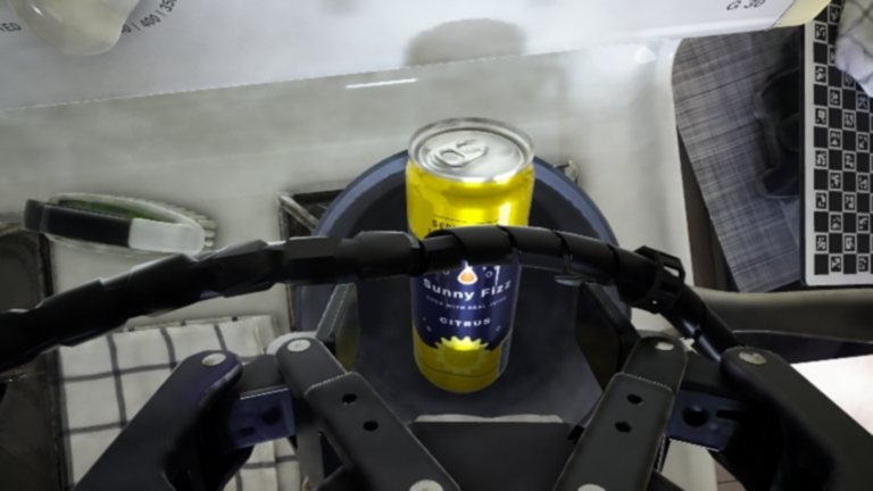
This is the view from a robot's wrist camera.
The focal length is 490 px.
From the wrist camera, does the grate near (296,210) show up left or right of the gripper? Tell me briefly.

The grate near (296,210) is positioned to the gripper's left.

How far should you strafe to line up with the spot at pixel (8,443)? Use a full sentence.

The lateral shift required before the jaws line up with the spot at pixel (8,443) is 33.7 cm to the left.

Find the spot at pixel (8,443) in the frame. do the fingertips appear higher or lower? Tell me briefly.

The fingertips are higher in the frame.

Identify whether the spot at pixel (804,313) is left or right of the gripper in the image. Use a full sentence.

The lateral correction needed for the spot at pixel (804,313) is to the right.

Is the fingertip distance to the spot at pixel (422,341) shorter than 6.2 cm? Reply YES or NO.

NO.

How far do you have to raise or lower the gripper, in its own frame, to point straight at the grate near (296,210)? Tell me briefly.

Move the gripper 1.3 cm down.

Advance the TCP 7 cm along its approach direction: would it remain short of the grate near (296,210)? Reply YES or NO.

YES.

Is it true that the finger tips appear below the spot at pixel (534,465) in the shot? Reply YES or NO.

NO.

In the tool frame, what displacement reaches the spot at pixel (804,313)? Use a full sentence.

Move 15.6 cm to the right, 2.8 cm down and 4.0 cm forward.

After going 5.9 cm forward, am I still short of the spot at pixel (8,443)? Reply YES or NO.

YES.

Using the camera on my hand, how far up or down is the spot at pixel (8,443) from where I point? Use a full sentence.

The vertical component of the spot at pixel (8,443)'s offset from the gripper axis, in the wrist image, is 19.3 cm down.

